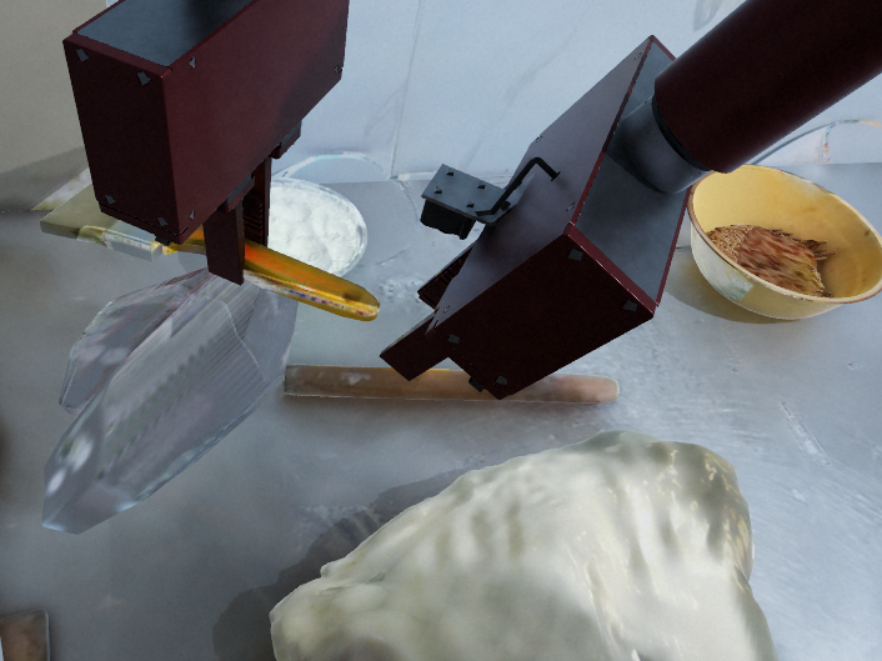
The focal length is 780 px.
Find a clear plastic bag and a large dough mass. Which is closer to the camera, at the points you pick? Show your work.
Clear plastic bag: at (131, 367), depth ≈ 60.1 cm
Large dough mass: at (611, 567), depth ≈ 50.3 cm
Comparison: 50.3 < 60.1
Answer: large dough mass
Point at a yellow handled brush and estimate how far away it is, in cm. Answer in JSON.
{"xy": [324, 284], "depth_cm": 44.2}
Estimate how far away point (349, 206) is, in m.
0.798
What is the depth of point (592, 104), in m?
0.356
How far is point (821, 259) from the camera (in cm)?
88.7
